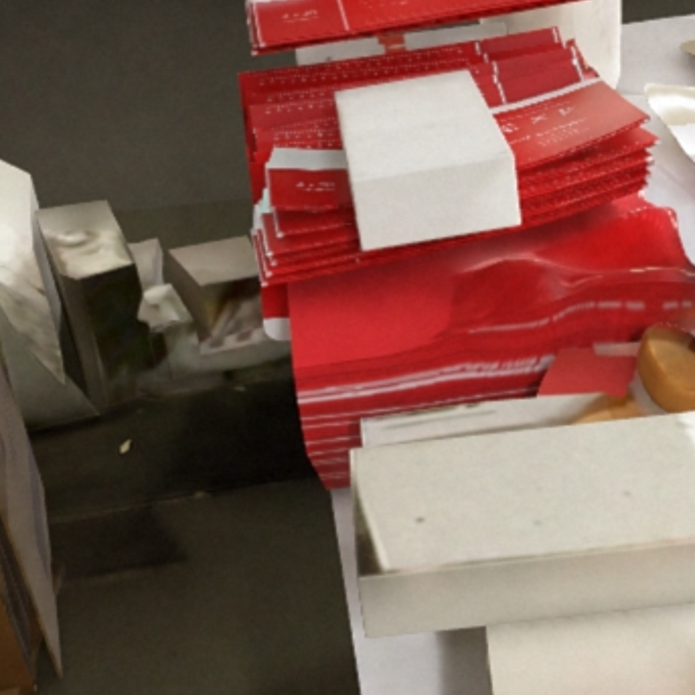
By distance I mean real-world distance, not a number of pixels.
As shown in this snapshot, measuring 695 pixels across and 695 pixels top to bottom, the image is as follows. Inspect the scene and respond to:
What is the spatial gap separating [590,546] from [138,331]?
6.083ft

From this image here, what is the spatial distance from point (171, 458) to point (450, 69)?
1326 mm

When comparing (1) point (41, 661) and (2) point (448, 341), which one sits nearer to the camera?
(2) point (448, 341)

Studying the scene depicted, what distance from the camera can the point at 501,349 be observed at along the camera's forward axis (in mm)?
1020

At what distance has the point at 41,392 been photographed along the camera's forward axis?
8.499ft

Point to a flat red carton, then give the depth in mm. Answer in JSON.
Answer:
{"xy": [535, 132], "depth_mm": 1181}

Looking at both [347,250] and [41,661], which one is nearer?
[347,250]

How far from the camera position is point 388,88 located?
119.9 centimetres

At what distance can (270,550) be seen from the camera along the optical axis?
7.539 ft

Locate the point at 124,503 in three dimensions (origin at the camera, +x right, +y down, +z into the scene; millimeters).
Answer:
(-388, 272, 2421)

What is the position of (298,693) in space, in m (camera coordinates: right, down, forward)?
(-0.072, 0.516, 2.062)

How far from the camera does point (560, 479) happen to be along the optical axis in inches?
32.92

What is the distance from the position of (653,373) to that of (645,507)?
0.553ft

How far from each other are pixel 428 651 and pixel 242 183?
2.352m

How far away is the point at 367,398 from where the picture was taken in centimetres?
102.8

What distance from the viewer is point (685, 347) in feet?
3.184

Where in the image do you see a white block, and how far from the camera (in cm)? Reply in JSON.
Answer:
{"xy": [410, 515], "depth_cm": 82.5}

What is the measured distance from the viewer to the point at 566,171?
109.4cm

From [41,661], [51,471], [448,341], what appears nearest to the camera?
[448,341]
